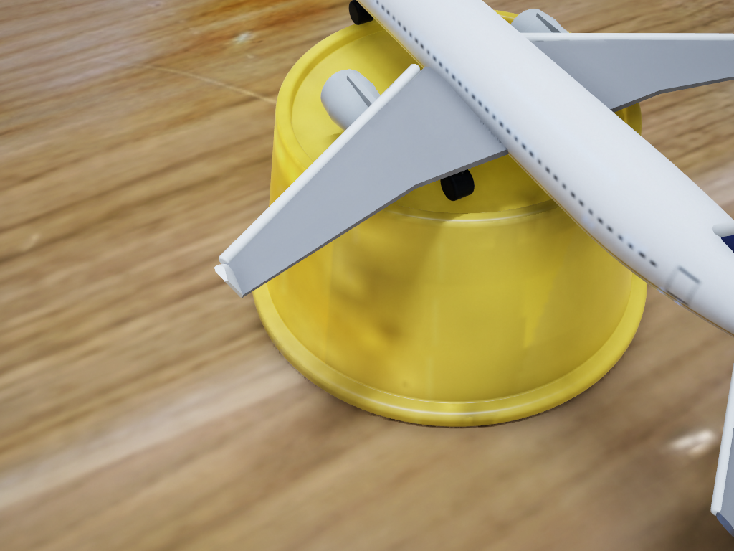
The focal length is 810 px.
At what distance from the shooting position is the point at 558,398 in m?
0.16

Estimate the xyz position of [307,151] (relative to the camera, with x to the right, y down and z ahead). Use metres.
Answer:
(-0.011, -0.023, 0.150)

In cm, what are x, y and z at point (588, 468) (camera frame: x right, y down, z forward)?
(4.2, 3.6, 15.3)

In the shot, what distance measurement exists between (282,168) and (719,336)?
0.324 ft

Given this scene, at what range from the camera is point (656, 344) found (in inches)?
6.77

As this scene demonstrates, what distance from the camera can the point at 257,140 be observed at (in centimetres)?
22.2

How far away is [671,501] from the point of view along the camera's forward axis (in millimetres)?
148

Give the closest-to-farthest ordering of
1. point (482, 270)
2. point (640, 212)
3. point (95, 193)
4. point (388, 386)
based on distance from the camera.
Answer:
point (640, 212) → point (482, 270) → point (388, 386) → point (95, 193)

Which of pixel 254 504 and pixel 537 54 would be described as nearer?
pixel 537 54

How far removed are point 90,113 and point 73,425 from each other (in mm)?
106

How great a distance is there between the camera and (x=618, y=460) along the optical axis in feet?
0.50

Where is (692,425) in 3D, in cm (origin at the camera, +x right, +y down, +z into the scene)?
(6.3, 2.9, 15.8)

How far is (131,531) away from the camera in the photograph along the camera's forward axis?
14.6 cm

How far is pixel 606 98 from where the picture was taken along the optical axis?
135mm

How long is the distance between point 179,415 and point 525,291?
73mm

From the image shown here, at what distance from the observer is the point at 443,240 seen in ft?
0.44

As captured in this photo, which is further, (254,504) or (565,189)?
(254,504)

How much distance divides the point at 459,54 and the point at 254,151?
9.8cm

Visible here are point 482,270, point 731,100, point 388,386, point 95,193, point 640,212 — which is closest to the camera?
point 640,212

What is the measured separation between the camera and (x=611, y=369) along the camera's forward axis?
0.551ft

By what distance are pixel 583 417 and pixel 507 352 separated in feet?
0.07

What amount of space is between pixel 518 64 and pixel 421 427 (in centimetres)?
7.2
